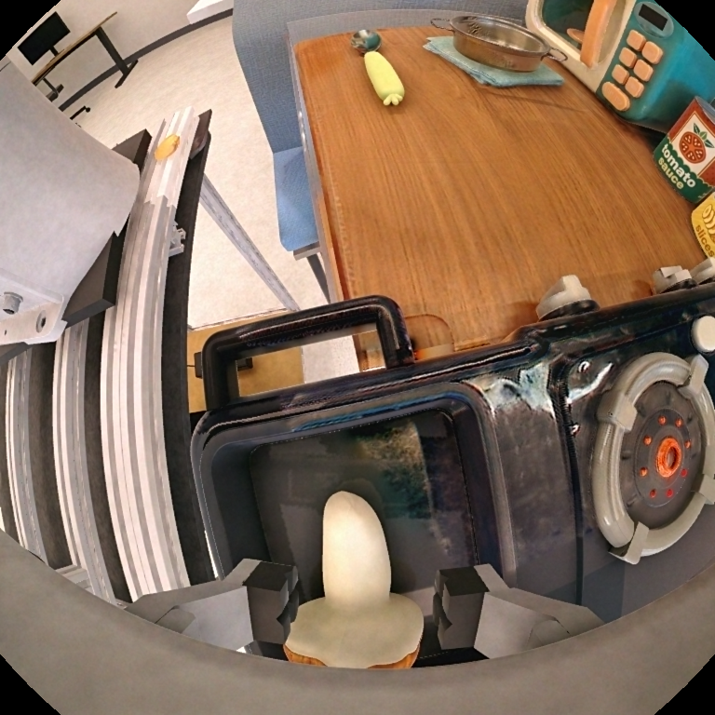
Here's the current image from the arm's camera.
* **jaw alignment to the light blue folded cloth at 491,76:** right by 11.0 centimetres / up by 32.2 centimetres
* **jaw alignment to the point at 265,471:** left by 4.4 centimetres / up by 2.4 centimetres
* **jaw alignment to the round metal container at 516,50:** right by 13.0 centimetres / up by 33.3 centimetres
* **jaw alignment to the point at 542,448:** right by 5.8 centimetres / up by 3.7 centimetres
* **jaw alignment to the point at 349,447:** left by 0.8 centimetres / up by 3.6 centimetres
* **the light blue folded cloth z distance from camera:** 18.4 centimetres
